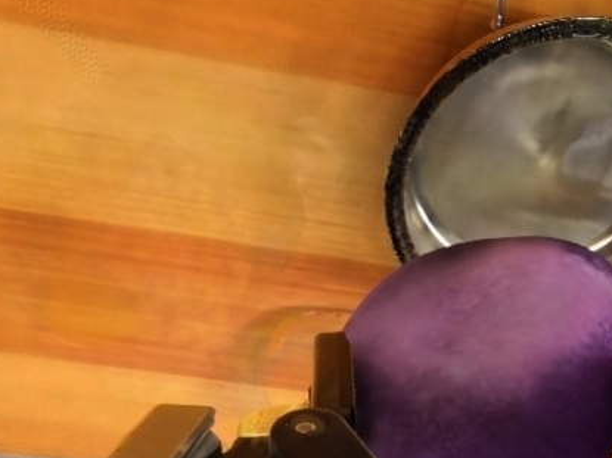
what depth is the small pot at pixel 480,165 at about 24.9 cm
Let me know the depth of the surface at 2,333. about 28.8 cm
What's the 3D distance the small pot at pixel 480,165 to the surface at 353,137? about 4.1 cm
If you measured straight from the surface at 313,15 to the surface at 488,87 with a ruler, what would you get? about 5.6 cm
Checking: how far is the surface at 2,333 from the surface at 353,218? about 13.2 cm
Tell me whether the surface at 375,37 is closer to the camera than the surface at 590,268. no
